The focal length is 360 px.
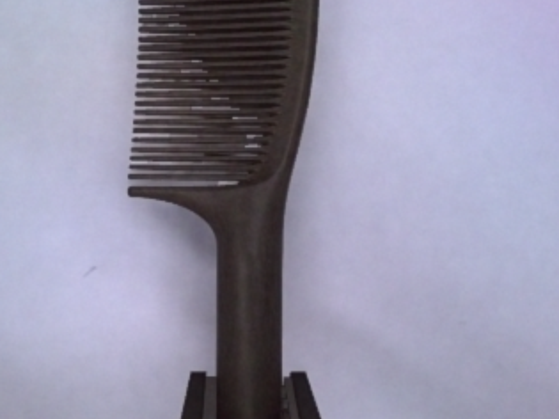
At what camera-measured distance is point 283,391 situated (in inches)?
4.07

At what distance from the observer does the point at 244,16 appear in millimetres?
98

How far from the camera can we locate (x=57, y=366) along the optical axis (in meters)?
0.14

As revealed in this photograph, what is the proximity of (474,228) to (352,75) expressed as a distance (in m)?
0.07

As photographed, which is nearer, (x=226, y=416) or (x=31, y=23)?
(x=226, y=416)

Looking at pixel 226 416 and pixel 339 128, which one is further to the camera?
pixel 339 128

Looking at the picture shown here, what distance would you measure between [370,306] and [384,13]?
0.11m

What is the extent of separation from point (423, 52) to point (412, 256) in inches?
3.04

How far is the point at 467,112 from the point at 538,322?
0.09m

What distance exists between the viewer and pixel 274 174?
0.10 metres

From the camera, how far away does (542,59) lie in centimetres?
14.8

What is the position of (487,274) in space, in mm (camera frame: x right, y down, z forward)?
(78, 24, 155)

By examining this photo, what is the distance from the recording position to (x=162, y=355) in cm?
14.1

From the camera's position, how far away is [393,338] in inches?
6.01

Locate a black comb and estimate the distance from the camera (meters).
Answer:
[245, 2], 0.100 meters

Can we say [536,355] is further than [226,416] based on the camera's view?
Yes

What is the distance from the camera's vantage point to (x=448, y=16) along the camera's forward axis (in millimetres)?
142

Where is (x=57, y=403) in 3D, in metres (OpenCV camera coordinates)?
(-0.089, 0.077, 0.137)
